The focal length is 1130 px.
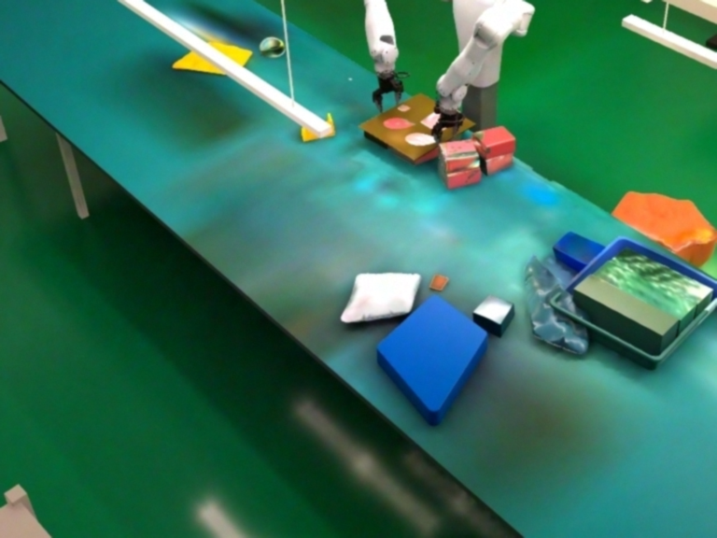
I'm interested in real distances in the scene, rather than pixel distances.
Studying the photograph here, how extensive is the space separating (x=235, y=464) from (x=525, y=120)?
8.587 feet

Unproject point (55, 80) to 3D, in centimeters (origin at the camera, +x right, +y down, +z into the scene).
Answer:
(-135.9, -84.4, 505.2)

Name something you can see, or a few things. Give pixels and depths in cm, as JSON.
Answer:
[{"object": "cardboard sheet", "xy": [391, 137], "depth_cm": 445.3}, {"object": "grey bag", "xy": [575, 342], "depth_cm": 359.3}, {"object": "white bag", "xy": [365, 296], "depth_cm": 378.6}, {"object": "large blue block", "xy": [420, 344], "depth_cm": 358.6}]

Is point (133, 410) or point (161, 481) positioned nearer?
point (161, 481)

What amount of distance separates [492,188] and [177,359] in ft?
4.938

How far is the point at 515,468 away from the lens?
10.767ft

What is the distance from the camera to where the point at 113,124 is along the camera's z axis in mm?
4759

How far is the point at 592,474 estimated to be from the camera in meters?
3.253

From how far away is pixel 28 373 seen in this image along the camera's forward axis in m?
4.709

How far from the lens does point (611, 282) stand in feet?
12.140

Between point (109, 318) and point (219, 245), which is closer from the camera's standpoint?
point (219, 245)

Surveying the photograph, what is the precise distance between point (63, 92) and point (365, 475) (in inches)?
86.02

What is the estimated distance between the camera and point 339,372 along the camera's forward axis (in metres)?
3.608

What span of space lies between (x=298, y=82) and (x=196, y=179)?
0.781 metres

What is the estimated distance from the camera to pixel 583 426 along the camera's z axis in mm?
3388

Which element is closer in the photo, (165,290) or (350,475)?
(350,475)

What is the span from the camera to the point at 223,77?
4998 millimetres

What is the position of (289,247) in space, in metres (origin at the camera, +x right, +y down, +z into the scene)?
(-0.249, -0.076, 4.088)
